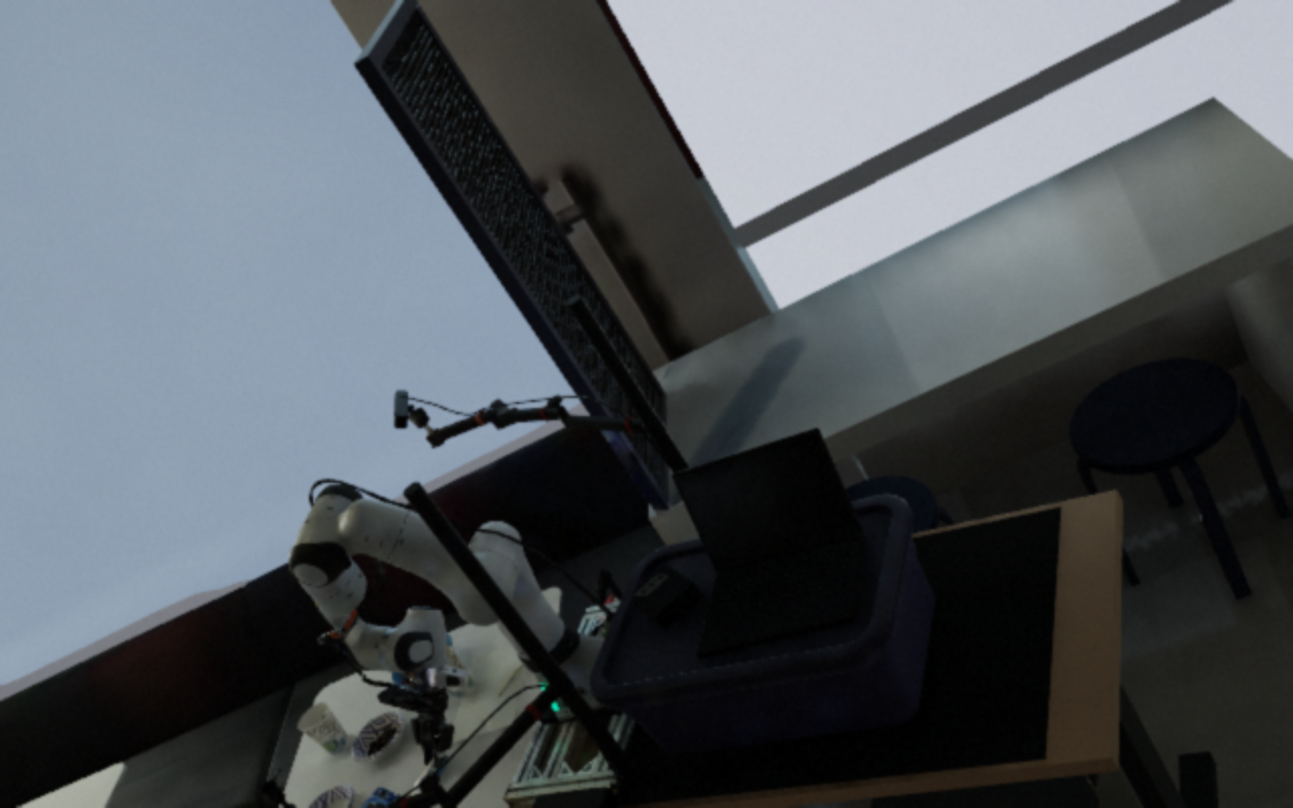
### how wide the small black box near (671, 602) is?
10 centimetres

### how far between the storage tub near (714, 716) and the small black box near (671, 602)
22 centimetres

